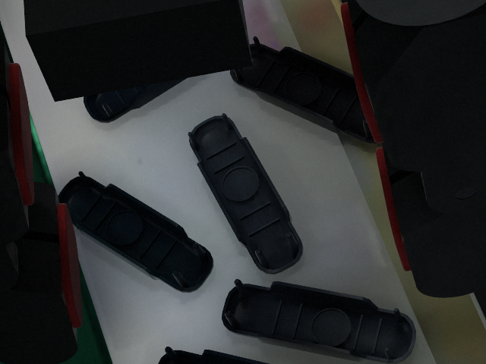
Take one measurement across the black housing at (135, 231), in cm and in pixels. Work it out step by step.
Actual size: about 2.8 cm
Opposite edges: (119, 257), (151, 207)
Size in pixels = sqrt((151 - 119)^2 + (257 - 207)^2) = 59 px
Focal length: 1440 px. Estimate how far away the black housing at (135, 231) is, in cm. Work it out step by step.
Distance from the camera = focal length * actual size / size in pixels = 1440 * 2.8 / 59 = 68.3 cm
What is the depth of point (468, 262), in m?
0.424
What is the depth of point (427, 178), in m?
0.377
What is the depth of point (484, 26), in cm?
32.4
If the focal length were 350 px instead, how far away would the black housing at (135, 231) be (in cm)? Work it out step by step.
Distance from the camera = focal length * actual size / size in pixels = 350 * 2.8 / 59 = 16.6 cm
